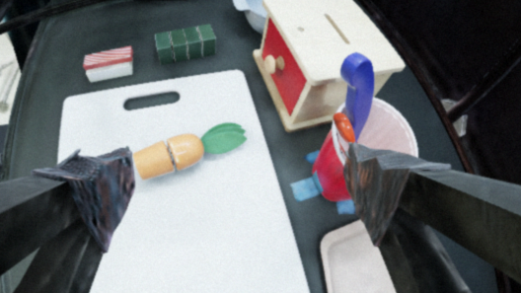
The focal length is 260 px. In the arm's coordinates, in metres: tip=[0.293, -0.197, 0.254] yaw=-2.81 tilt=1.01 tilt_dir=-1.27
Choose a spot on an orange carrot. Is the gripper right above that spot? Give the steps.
Orange carrot: pixel (186, 146)
Where the gripper would land: (221, 231)
Offset right in the picture ≈ -0.040 m
Offset up in the picture ≈ 0.085 m
Picture right, in the arm's axes = (cos(yaw), sin(yaw)) = (cos(-2.81), sin(-2.81)) = (-0.946, -0.326)
Picture up, in the arm's axes = (-sin(yaw), cos(yaw)) = (0.326, -0.946)
Move = offset right × picture right + offset up × picture up = -0.040 × (-0.946, -0.326) + 0.085 × (0.326, -0.946) = (0.066, -0.067) m
Target = tip + move = (0.293, -0.197) + (0.066, -0.067) = (0.359, -0.264) m
Length of the move = √(0.066² + (-0.067)²) = 0.094 m
Lined up (within 0.02 m)? 0.094 ≥ 0.02, so no
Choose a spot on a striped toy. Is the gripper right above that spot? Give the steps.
Striped toy: pixel (122, 57)
Where the gripper would land: (221, 231)
Offset right in the picture ≈ -0.149 m
Offset up in the picture ≈ 0.224 m
Picture right, in the arm's axes = (cos(yaw), sin(yaw)) = (cos(-2.81), sin(-2.81)) = (-0.946, -0.326)
Picture up, in the arm's axes = (-sin(yaw), cos(yaw)) = (0.326, -0.946)
Move = offset right × picture right + offset up × picture up = -0.149 × (-0.946, -0.326) + 0.224 × (0.326, -0.946) = (0.214, -0.163) m
Target = tip + move = (0.293, -0.197) + (0.214, -0.163) = (0.507, -0.360) m
Length of the move = √(0.214² + (-0.163)²) = 0.269 m
Lined up (within 0.02 m)? 0.269 ≥ 0.02, so no
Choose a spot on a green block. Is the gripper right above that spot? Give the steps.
Green block: pixel (180, 45)
Where the gripper would land: (221, 231)
Offset right in the picture ≈ -0.066 m
Offset up in the picture ≈ 0.247 m
Picture right, in the arm's axes = (cos(yaw), sin(yaw)) = (cos(-2.81), sin(-2.81)) = (-0.946, -0.326)
Picture up, in the arm's axes = (-sin(yaw), cos(yaw)) = (0.326, -0.946)
Move = offset right × picture right + offset up × picture up = -0.066 × (-0.946, -0.326) + 0.247 × (0.326, -0.946) = (0.143, -0.212) m
Target = tip + move = (0.293, -0.197) + (0.143, -0.212) = (0.436, -0.409) m
Length of the move = √(0.143² + (-0.212)²) = 0.256 m
Lined up (within 0.02 m)? 0.256 ≥ 0.02, so no
